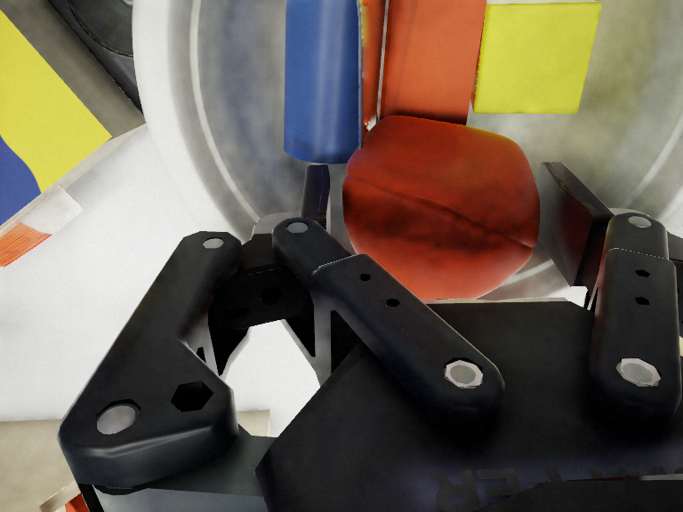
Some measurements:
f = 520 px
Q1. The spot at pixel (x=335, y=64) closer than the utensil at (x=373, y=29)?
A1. no

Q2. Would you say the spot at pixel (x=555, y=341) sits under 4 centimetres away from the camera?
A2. no

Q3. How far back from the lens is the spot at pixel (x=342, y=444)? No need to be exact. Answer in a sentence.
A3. The image puts the spot at pixel (x=342, y=444) at a depth of 7 centimetres.

